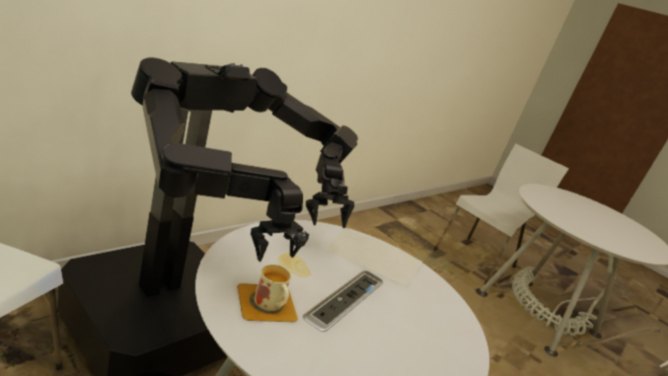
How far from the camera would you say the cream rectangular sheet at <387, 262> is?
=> 1.72 meters
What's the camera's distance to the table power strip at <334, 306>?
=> 1.40 meters
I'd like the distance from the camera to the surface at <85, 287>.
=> 1.86 meters
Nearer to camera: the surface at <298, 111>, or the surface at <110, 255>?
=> the surface at <298, 111>
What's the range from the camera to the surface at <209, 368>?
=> 1.99 meters
